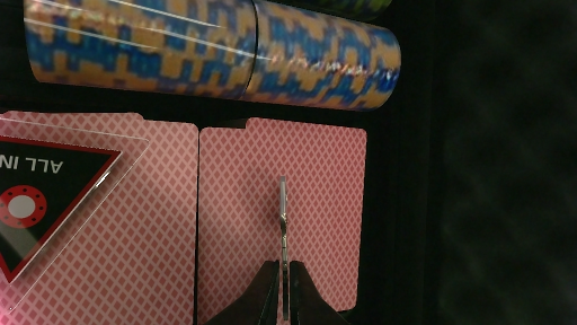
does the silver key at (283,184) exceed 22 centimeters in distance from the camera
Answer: nope
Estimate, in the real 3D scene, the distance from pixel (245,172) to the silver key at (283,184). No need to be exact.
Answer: 2 centimeters
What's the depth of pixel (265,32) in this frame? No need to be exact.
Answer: 13 centimeters
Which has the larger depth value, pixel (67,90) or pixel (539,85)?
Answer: pixel (539,85)
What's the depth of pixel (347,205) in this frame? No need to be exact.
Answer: 18 centimeters
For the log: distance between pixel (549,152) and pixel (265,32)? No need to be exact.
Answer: 12 centimeters
